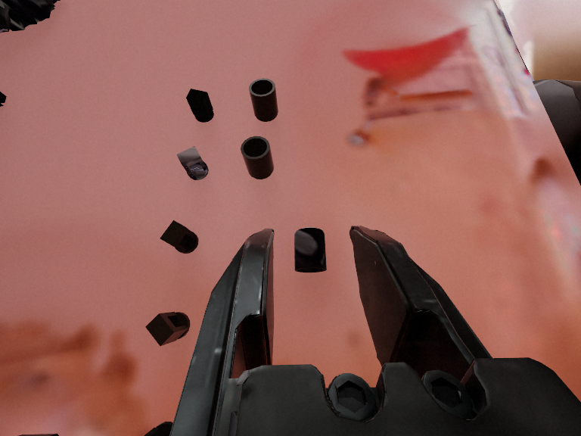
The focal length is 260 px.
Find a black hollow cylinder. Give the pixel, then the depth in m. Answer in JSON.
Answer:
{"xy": [269, 112], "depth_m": 0.150}

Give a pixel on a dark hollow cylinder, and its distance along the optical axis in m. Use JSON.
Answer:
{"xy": [255, 158], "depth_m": 0.125}

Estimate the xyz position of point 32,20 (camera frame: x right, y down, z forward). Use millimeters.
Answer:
(-184, -141, 185)

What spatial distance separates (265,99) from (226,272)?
0.10m

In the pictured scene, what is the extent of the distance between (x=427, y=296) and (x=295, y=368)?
0.04 metres

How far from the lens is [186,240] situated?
12.9 cm

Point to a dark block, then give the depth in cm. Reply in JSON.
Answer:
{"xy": [178, 236], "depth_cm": 11.6}

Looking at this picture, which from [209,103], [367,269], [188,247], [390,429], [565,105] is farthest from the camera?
[565,105]

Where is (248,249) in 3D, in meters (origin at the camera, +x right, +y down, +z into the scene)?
(-0.012, 0.009, 0.075)

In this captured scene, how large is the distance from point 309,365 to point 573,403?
27 millimetres

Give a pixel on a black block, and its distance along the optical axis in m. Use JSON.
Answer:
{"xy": [203, 107], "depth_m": 0.148}

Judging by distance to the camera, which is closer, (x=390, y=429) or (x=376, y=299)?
(x=390, y=429)

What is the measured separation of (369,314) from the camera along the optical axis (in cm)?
8.3

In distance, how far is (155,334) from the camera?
0.10m

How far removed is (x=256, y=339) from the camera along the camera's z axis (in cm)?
5.9

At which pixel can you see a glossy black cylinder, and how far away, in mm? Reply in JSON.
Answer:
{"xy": [307, 263], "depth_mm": 114}

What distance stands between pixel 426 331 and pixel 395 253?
0.068 feet

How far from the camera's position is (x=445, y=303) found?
65 millimetres

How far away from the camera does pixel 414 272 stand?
0.07 metres

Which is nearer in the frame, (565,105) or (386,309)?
(386,309)

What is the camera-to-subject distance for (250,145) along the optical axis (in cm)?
13.4

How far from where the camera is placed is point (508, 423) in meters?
0.03
